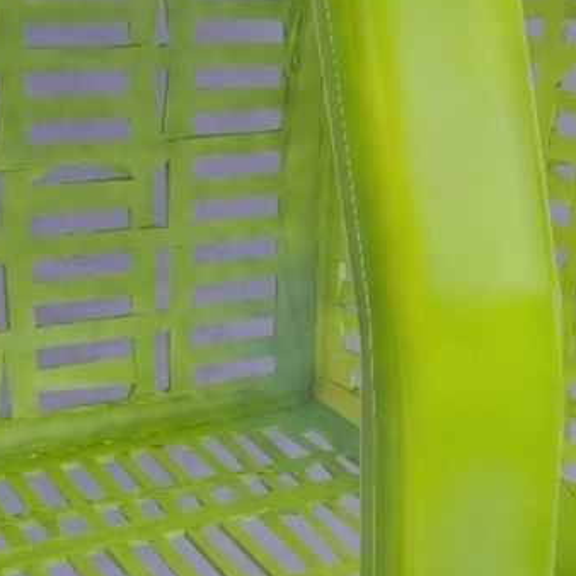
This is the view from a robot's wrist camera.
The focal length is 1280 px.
In camera coordinates, the green basket at [370, 0] has a depth of 0.055 m.
In camera coordinates, pixel [11, 241] has a depth of 0.385 m.
In camera coordinates, pixel [218, 358] has a depth of 0.433 m.
In camera coordinates, pixel [258, 212] has a depth of 0.701 m.
In camera coordinates, pixel [92, 432] has a depth of 0.415 m.
In camera coordinates, pixel [40, 249] has a depth of 0.391 m.
